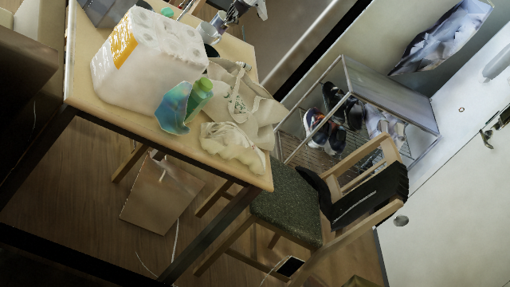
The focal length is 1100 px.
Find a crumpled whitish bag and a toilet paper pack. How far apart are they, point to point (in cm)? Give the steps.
Crumpled whitish bag: pixel (226, 135), depth ≈ 408.3 cm
Toilet paper pack: pixel (156, 46), depth ≈ 381.4 cm
Offset across the image ≈ 38.7 cm
Depth offset = 408.3 - 381.4 = 26.9 cm
Total distance = √(offset across the image² + depth offset²) = √(38.7² + 26.9²) = 47.1 cm
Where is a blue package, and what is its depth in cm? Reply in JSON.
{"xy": [171, 111], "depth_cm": 394.8}
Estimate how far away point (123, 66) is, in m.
3.84
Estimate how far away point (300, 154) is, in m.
6.04
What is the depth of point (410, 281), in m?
5.51
